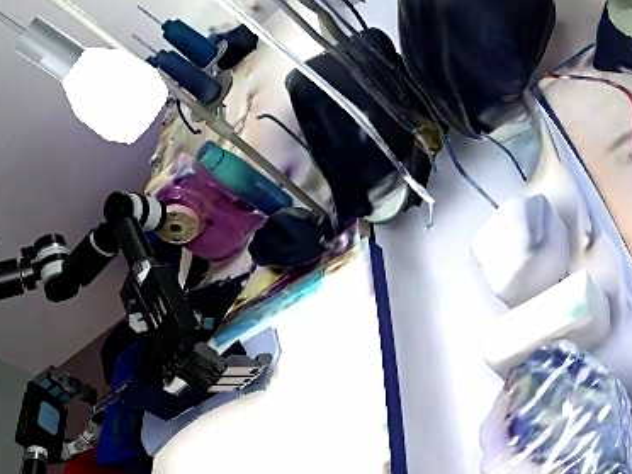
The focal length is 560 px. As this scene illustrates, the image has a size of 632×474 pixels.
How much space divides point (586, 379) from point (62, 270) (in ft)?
3.122

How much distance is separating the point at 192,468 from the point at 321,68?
2.502ft

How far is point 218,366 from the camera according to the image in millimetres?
818

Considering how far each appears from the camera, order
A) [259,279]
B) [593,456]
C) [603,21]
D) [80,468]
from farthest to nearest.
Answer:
1. [80,468]
2. [259,279]
3. [603,21]
4. [593,456]

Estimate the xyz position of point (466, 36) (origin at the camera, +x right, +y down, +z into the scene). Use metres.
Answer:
(0.230, -0.305, 0.793)

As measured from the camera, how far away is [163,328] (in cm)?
85.9

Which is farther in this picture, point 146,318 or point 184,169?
point 184,169

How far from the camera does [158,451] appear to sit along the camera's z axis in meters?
1.029

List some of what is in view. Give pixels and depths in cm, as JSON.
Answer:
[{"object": "white chunk", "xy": [520, 245], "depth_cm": 82.1}]

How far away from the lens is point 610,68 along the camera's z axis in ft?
2.392

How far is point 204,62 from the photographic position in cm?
105.5

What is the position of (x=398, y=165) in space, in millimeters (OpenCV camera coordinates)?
(107, -93, 716)

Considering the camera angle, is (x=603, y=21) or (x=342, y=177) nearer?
(x=603, y=21)

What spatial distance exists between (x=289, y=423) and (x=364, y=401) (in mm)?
145

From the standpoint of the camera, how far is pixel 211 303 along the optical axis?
3.724 ft

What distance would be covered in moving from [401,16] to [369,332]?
0.561 metres

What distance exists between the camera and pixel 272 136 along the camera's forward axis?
4.651ft

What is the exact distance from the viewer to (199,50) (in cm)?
104.0
